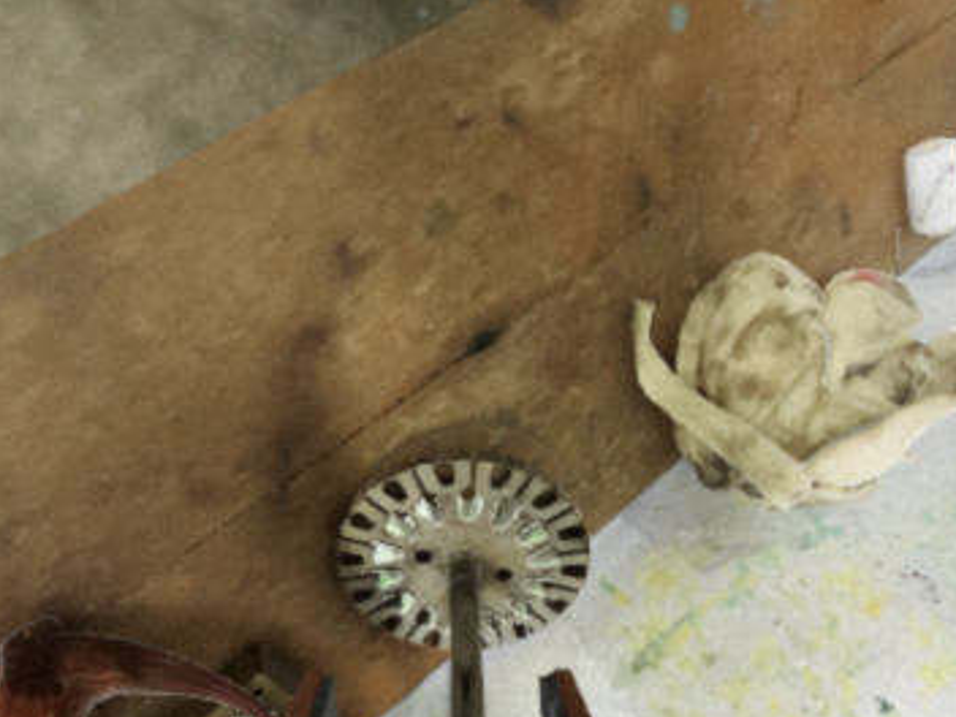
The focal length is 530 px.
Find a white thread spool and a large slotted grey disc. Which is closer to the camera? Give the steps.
White thread spool: pixel (935, 156), depth ~ 40.1 cm
Large slotted grey disc: pixel (468, 566), depth ~ 27.7 cm
Depths: 27.7 < 40.1
Closer: large slotted grey disc
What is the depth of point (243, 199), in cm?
23.8
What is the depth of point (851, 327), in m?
0.32
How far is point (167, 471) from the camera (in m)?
0.25
